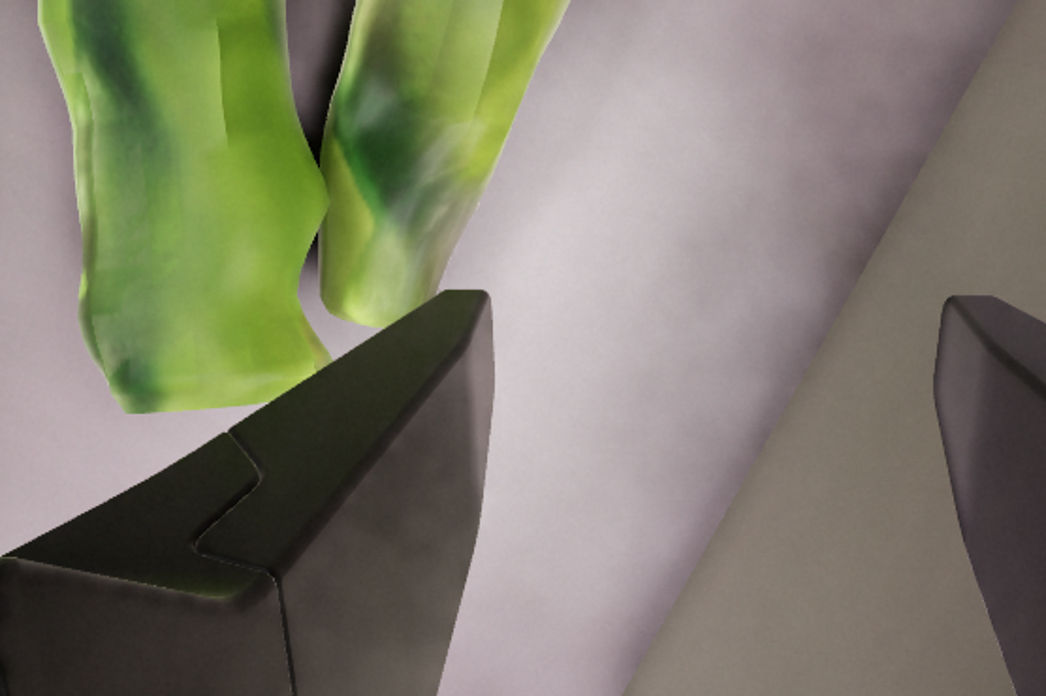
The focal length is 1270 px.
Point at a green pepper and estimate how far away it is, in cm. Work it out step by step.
Position in the image: (219, 196)
Opposite edges: (68, 109), (291, 80)
Size in the image = sqrt((291 - 68)^2 + (109 - 80)^2) = 225 px
True size ≈ 3.7 cm
Distance = focal length * true size / size in the image = 1270 * 3.7 / 225 = 20.9 cm
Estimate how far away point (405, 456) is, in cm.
8.3
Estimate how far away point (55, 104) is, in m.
0.233
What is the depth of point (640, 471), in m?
0.272
